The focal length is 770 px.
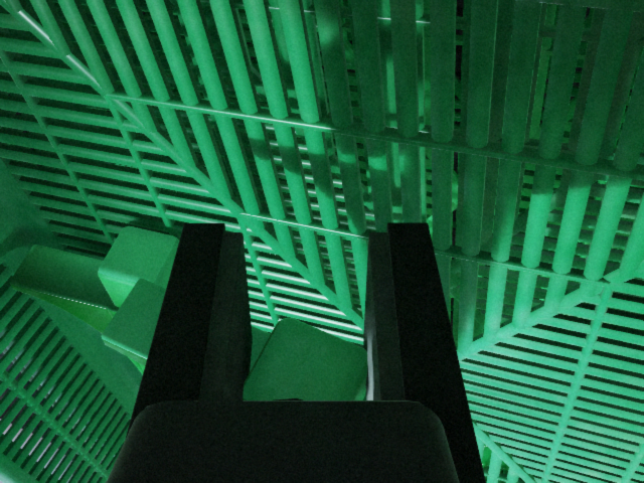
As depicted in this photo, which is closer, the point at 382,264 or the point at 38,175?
the point at 382,264

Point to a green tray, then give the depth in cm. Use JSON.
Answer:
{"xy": [584, 405], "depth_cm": 21.3}

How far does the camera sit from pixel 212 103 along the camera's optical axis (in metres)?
0.159

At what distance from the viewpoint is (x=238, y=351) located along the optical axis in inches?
4.68

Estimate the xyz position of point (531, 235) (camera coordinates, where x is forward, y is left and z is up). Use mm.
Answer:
(161, -44, 1)

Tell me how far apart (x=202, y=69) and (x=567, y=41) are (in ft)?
0.227

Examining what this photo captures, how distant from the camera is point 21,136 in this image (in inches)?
7.63

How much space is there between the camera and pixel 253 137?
0.164m

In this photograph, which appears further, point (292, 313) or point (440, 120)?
point (292, 313)

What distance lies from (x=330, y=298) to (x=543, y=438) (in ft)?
0.289

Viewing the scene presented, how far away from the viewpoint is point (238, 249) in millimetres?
121

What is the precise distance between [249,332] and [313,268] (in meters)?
0.066

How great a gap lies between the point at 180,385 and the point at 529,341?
0.120 meters

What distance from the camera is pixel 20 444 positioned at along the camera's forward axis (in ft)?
0.881

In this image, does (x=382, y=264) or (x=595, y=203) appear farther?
(x=595, y=203)

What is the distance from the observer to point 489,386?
0.740ft

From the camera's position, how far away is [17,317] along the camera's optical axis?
0.820 feet

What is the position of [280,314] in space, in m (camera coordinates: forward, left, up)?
(0.228, 0.012, -0.022)
